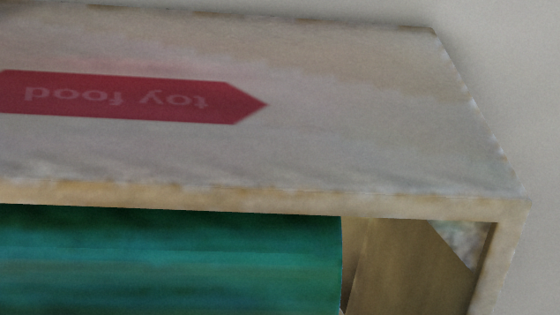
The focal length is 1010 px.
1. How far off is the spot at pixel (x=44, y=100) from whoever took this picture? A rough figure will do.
It's roughly 7 in from the lens.
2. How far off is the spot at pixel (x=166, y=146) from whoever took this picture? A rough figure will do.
It's roughly 6 in from the lens.
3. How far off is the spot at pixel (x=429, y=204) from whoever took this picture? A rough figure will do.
It's roughly 6 in from the lens.
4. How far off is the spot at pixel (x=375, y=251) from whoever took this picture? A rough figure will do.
It's roughly 9 in from the lens.
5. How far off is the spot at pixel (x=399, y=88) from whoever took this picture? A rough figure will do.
It's roughly 8 in from the lens.
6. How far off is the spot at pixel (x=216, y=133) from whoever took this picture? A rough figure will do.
It's roughly 7 in from the lens.
